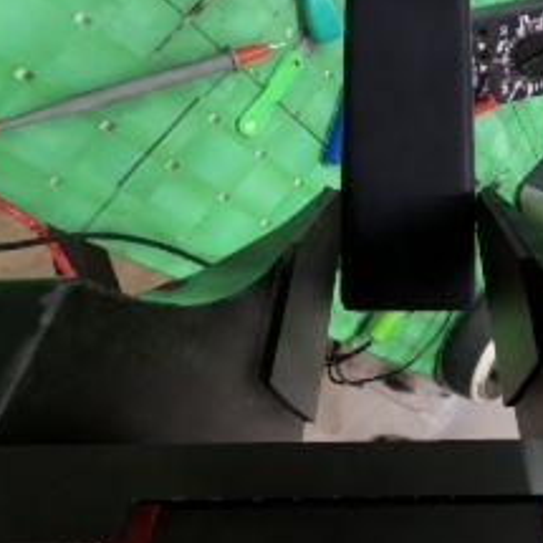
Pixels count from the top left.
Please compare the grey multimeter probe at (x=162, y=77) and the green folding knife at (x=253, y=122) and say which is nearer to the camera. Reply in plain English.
Comparing the grey multimeter probe at (x=162, y=77) and the green folding knife at (x=253, y=122), the smaller distance from the camera belongs to the grey multimeter probe.
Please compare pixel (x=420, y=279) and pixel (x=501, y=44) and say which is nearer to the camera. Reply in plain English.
Comparing pixel (x=420, y=279) and pixel (x=501, y=44), the smaller distance from the camera belongs to pixel (x=420, y=279).
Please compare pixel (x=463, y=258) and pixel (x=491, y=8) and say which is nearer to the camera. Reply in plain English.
Comparing pixel (x=463, y=258) and pixel (x=491, y=8), the smaller distance from the camera belongs to pixel (x=463, y=258).
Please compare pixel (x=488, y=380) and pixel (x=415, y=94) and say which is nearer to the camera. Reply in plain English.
Comparing pixel (x=488, y=380) and pixel (x=415, y=94), the smaller distance from the camera belongs to pixel (x=415, y=94).
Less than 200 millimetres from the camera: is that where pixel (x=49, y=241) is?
no
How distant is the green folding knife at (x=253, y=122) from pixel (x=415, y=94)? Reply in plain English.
Pixel (x=415, y=94) and the green folding knife at (x=253, y=122) sit about 182 millimetres from each other.
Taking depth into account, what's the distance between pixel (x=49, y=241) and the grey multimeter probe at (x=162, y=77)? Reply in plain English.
The estimated distance from the grey multimeter probe at (x=162, y=77) to pixel (x=49, y=241) is 106 millimetres.
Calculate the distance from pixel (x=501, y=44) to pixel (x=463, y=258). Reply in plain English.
The 3D distance between pixel (x=501, y=44) and pixel (x=463, y=258) comes to 257 millimetres.
